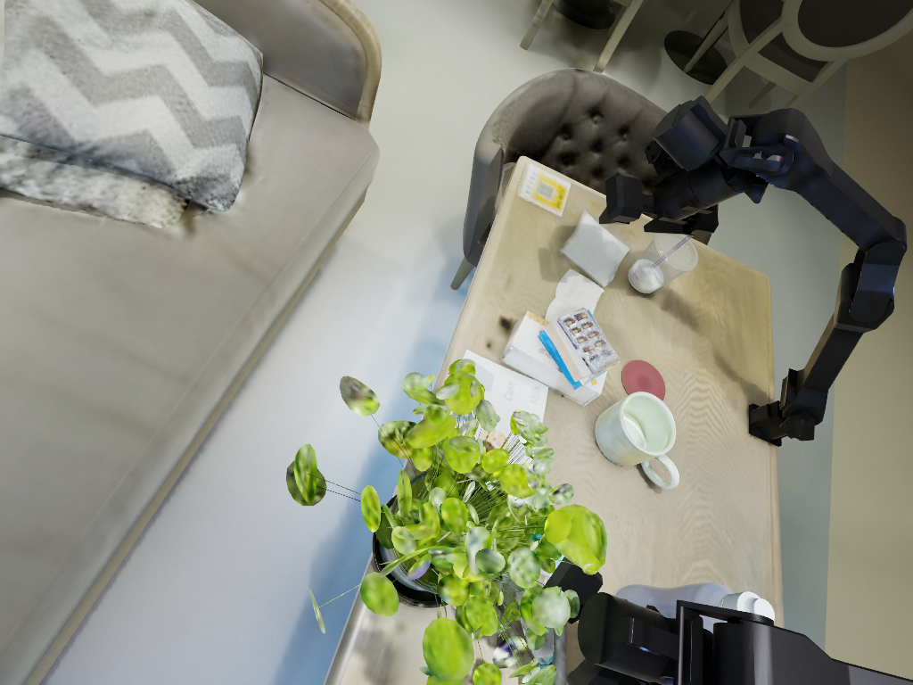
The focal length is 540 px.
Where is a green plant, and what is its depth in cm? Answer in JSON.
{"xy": [454, 545], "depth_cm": 54.5}
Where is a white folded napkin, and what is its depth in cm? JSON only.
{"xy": [586, 242], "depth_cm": 105.7}
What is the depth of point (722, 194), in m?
0.667
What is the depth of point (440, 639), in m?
0.448
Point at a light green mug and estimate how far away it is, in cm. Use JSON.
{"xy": [644, 427], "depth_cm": 89.9}
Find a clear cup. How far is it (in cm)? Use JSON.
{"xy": [642, 269], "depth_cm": 101.5}
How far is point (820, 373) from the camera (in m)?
0.826
